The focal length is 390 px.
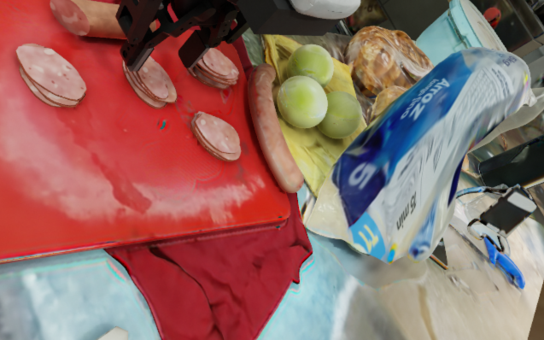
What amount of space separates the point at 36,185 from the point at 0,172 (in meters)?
0.02

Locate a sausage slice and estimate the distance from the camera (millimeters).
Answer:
(140, 95), 399 millimeters

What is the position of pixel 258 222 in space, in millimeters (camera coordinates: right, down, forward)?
(-15, 57, 434)

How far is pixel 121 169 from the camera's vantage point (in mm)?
354

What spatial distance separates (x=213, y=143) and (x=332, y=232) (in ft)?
0.63

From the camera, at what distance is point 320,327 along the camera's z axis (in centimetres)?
44.7

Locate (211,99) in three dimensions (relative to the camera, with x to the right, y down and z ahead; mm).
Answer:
(-72, -84, 469)

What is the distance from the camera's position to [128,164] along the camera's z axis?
361 mm

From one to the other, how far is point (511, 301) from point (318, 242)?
1.911 feet

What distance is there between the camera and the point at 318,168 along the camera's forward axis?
56.2 centimetres

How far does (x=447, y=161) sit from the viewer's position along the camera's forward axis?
20.27 inches

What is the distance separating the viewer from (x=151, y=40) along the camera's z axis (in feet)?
1.09

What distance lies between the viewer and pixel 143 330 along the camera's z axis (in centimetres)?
32.2

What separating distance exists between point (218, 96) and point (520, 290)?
83.9cm

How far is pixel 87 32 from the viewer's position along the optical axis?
375 millimetres

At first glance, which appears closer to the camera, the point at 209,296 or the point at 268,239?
the point at 209,296

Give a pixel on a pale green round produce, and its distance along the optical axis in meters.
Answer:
(310, 107), 0.525 meters

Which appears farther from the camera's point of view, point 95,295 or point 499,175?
point 499,175

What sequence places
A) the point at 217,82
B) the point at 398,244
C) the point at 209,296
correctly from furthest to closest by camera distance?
the point at 398,244, the point at 217,82, the point at 209,296
